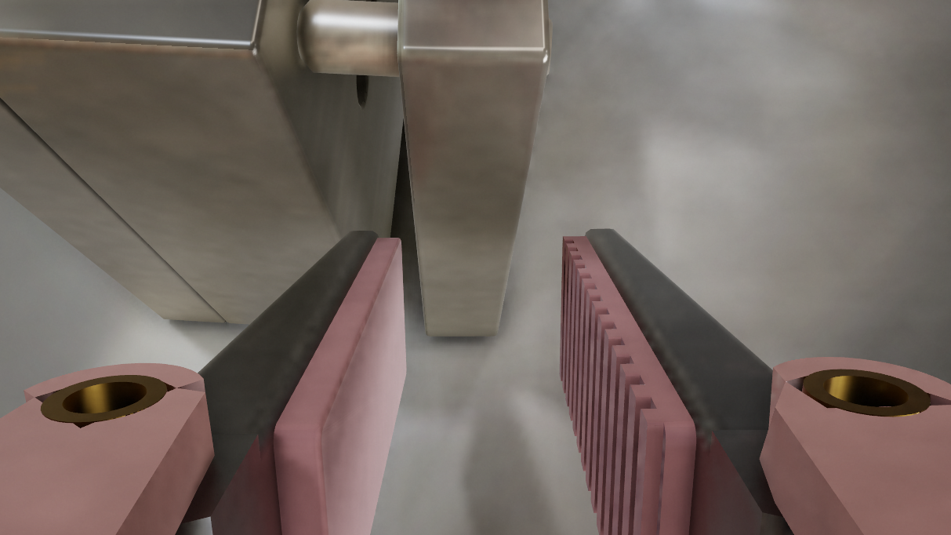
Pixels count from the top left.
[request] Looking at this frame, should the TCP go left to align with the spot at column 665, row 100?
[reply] No
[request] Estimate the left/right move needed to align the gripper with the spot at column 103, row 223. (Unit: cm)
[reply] Maybe 5.5 cm left.
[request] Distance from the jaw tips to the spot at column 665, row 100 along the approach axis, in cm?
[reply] It's 8.4 cm.
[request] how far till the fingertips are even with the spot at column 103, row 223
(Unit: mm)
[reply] 14 mm.
